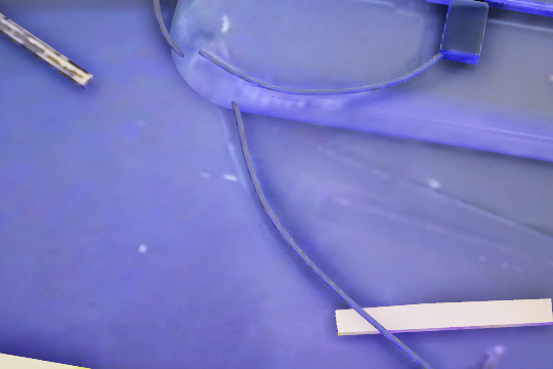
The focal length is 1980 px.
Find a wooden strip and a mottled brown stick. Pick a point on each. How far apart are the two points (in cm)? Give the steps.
Wooden strip: pixel (523, 308), depth ≈ 81.1 cm
Mottled brown stick: pixel (72, 69), depth ≈ 86.7 cm
Offset in the image plane ≈ 21.5 cm
Depth offset = 86.7 − 81.1 = 5.6 cm
Distance = √(offset in the image plane² + depth offset²) = √(21.5² + 5.6²) = 22.2 cm
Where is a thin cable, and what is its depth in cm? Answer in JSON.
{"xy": [427, 66], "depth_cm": 84.3}
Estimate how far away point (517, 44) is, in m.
0.854
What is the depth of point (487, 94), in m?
0.843
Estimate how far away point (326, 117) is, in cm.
85.4
